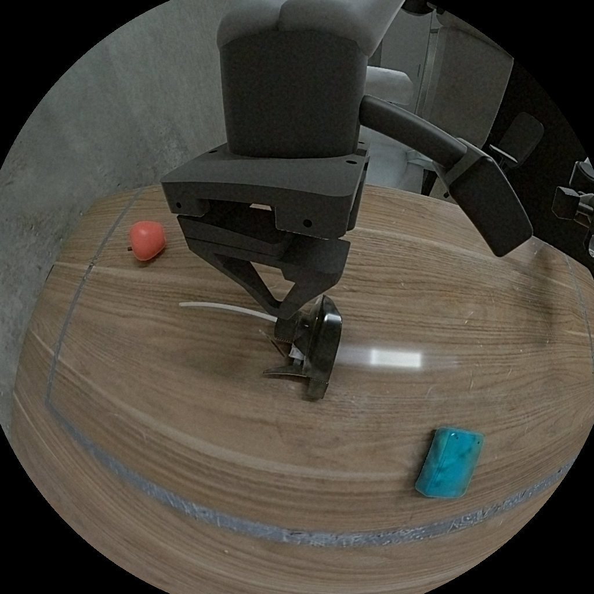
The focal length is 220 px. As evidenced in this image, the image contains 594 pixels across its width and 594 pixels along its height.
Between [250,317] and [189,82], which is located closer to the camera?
[250,317]

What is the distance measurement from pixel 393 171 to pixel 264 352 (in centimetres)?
57.6

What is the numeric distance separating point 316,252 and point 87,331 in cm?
36.2

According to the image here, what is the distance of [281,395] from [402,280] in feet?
0.597

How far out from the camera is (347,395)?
188 millimetres

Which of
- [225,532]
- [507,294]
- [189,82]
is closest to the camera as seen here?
[225,532]

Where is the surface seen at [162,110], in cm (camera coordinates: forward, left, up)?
(51.3, 50.5, 69.8)

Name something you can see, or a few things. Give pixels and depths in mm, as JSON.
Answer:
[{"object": "black spray nozzle", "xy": [318, 334], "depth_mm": 188}, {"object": "small turquoise block", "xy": [442, 459], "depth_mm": 124}]

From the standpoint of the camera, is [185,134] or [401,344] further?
[185,134]

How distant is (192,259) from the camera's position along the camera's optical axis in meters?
0.268

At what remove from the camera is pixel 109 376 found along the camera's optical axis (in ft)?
0.652

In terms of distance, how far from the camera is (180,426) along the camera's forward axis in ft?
0.582

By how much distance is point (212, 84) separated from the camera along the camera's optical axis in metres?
0.697

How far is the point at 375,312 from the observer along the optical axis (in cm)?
22.3

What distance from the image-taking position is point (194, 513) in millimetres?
132

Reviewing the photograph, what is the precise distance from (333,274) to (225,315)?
183 mm

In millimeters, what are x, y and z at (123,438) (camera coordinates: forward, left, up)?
(165, 202, -164)

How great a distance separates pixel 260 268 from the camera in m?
0.254
